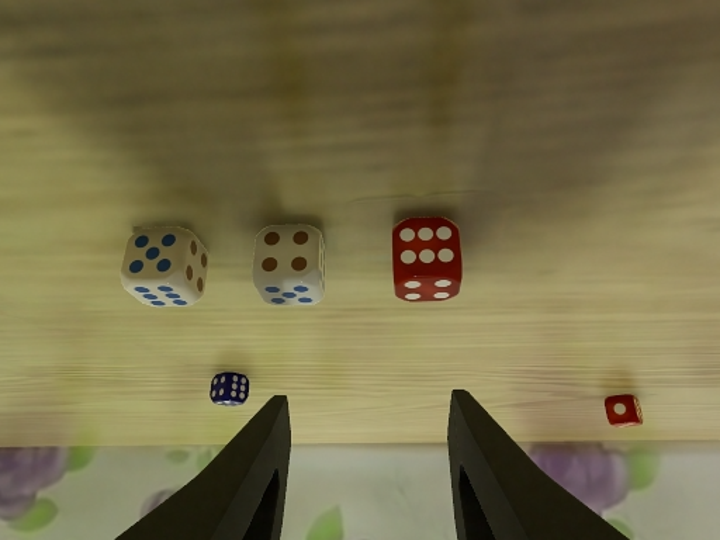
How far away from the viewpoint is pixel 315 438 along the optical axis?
15.58 inches

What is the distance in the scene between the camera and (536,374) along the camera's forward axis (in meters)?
0.222

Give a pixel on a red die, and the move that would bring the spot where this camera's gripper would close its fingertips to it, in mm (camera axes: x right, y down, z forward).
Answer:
[438, 273], offset (13, -31, -12)

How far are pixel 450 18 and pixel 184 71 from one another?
0.122 ft

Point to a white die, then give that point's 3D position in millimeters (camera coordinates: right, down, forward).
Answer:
(182, 277), at (-37, 2, 106)

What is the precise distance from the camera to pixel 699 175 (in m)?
0.094

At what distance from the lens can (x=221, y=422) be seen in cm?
33.4

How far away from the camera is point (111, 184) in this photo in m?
0.097

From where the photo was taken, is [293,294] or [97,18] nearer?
[97,18]

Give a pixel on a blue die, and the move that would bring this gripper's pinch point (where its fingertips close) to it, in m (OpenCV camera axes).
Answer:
[224,386], offset (-0.059, 0.017, 0.104)

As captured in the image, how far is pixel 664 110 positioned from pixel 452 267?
0.043 m

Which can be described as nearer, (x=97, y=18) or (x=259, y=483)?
(x=97, y=18)

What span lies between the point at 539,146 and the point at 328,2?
0.044 m

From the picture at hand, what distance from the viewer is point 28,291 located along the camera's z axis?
143 millimetres

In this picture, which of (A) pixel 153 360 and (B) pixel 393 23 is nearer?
(B) pixel 393 23

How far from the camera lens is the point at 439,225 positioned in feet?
0.343

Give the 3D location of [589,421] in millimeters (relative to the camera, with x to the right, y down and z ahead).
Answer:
(146, 96, 325)

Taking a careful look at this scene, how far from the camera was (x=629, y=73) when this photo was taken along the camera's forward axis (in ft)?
0.239

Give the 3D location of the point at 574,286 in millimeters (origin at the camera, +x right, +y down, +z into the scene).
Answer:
(58, 4, 138)
